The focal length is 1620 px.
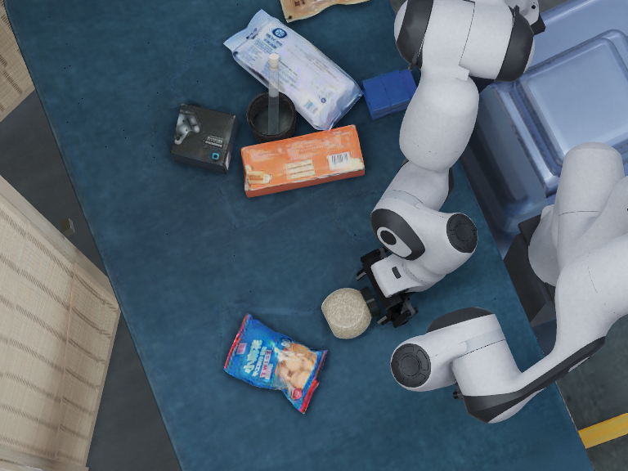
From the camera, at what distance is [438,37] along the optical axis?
2.465 metres

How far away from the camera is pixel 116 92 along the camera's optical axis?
3.130 metres

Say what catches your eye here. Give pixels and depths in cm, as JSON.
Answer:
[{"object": "blue snack bag", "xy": [297, 361], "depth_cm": 299.1}, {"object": "orange box", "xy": [284, 163], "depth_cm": 304.0}, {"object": "speckled jar", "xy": [356, 319], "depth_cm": 296.9}, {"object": "black box", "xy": [215, 142], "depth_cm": 303.0}, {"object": "clear tube", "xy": [274, 85], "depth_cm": 299.6}]

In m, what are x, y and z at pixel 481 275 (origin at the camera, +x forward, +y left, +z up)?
(3.044, -0.315, -0.075)

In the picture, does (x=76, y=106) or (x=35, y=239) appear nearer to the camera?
(x=35, y=239)

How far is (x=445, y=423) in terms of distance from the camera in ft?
9.831

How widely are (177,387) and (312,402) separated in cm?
25.4

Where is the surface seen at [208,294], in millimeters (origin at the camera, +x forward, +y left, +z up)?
(3053, 198, -112)

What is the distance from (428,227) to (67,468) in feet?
3.841

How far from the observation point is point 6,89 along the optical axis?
373.9 centimetres

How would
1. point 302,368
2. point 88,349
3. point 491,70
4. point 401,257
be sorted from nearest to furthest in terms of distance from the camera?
point 491,70
point 401,257
point 302,368
point 88,349

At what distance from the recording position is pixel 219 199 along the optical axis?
3.086 metres

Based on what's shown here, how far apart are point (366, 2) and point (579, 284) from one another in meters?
0.984

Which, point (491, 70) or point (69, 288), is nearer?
point (491, 70)

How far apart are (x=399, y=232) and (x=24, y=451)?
0.863m

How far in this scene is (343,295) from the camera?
9.769 ft

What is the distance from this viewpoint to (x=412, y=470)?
2982mm

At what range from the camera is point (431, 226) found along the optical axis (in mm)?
2725
